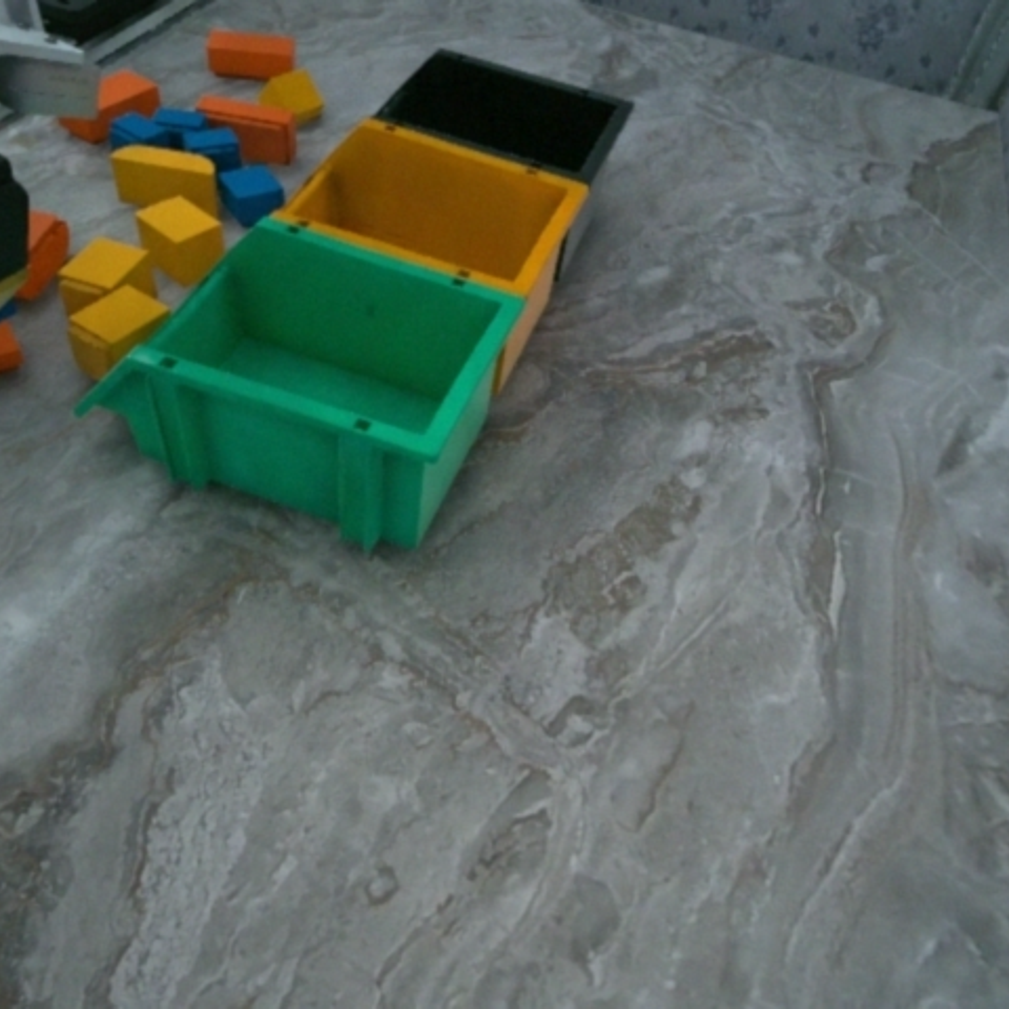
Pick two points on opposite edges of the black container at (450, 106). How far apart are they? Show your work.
True size ≈ 14.8 cm
Edge pixels: (435, 51), (599, 196)
Size in the image = √((599 - 435)² + (196 - 51)²) = 219 px
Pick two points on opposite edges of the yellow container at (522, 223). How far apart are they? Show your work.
True size ≈ 15.3 cm
Edge pixels: (348, 136), (548, 298)
Size in the image = √((548 - 348)² + (298 - 136)²) = 257 px
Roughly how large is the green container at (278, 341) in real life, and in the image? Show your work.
True size ≈ 16.4 cm
Edge pixels: (162, 324), (476, 436)
Size in the image = √((476 - 162)² + (436 - 324)²) = 333 px
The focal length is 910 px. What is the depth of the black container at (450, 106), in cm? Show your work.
Distance = focal length · true size / size in the image = 910 · 14.8 / 219 = 61.5 cm
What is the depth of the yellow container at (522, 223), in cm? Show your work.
Distance = focal length · true size / size in the image = 910 · 15.3 / 257 = 54.2 cm
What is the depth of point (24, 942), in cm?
30.6
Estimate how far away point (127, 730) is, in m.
0.359
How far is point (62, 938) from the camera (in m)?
0.309
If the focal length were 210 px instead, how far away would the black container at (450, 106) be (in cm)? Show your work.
Distance = focal length · true size / size in the image = 210 · 14.8 / 219 = 14.2 cm
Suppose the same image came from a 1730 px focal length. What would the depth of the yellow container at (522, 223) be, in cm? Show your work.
Distance = focal length · true size / size in the image = 1730 · 15.3 / 257 = 103.0 cm
